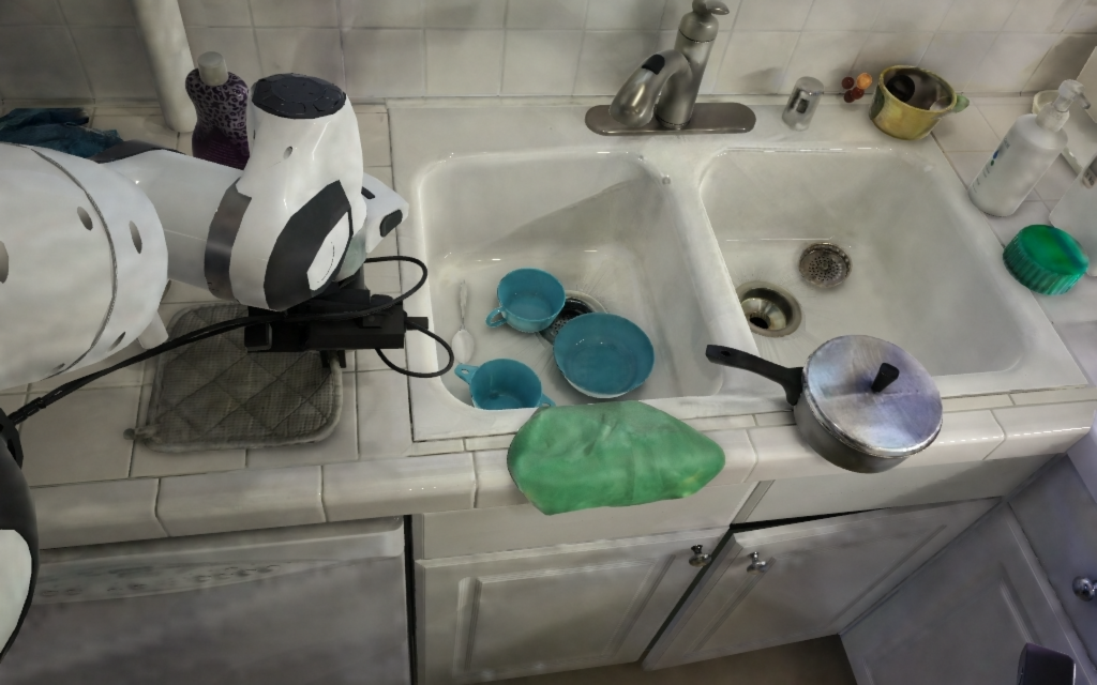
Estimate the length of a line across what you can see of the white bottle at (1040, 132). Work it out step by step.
Physical size ≈ 20.8 cm
Edge pixels: (980, 210), (1079, 83)
Size in pixels = √((1079 - 980)² + (210 - 83)²) = 161 px
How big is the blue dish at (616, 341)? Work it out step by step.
Physical size ≈ 13.5 cm
Edge pixels: (562, 374), (644, 333)
Size in pixels = √((644 - 562)² + (374 - 333)²) = 92 px
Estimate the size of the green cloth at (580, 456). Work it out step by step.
Physical size ≈ 23.0 cm
Edge pixels: (506, 465), (713, 440)
Size in pixels = √((713 - 506)² + (465 - 440)²) = 209 px
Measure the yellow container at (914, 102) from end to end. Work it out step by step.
Physical size ≈ 12.0 cm
Edge pixels: (904, 140), (932, 71)
Size in pixels = √((932 - 904)² + (140 - 71)²) = 74 px
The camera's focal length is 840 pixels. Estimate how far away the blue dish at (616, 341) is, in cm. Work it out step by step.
Depth = focal length × physical size / size in pixels = 840 × 13.5 / 92 = 123.3 cm
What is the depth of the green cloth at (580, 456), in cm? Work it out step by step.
Depth = focal length × physical size / size in pixels = 840 × 23.0 / 209 = 92.4 cm
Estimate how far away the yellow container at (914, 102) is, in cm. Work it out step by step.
Depth = focal length × physical size / size in pixels = 840 × 12.0 / 74 = 136.2 cm
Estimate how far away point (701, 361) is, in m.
1.12
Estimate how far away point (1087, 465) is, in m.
1.02
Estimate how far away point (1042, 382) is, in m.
1.05
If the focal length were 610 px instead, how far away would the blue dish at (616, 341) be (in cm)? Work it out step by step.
Depth = focal length × physical size / size in pixels = 610 × 13.5 / 92 = 89.5 cm
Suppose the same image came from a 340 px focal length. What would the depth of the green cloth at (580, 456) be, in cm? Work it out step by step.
Depth = focal length × physical size / size in pixels = 340 × 23.0 / 209 = 37.4 cm
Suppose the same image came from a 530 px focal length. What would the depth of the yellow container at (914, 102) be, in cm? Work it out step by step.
Depth = focal length × physical size / size in pixels = 530 × 12.0 / 74 = 85.9 cm
